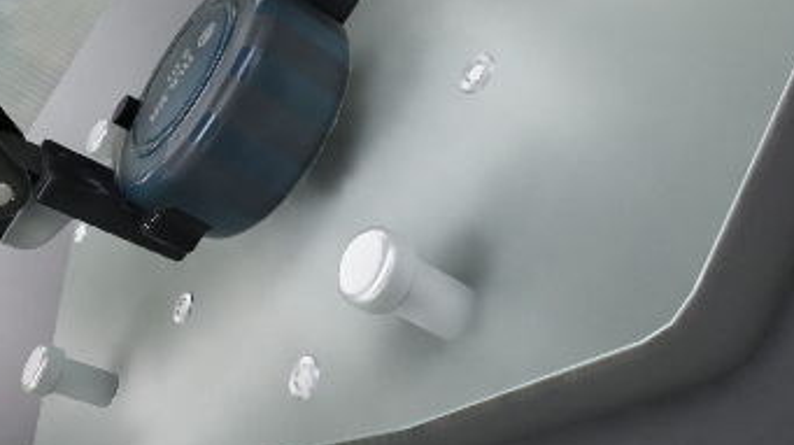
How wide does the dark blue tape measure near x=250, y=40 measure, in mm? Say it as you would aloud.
sixty millimetres
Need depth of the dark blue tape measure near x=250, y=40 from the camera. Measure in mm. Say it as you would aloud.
one hundred fifty-six millimetres
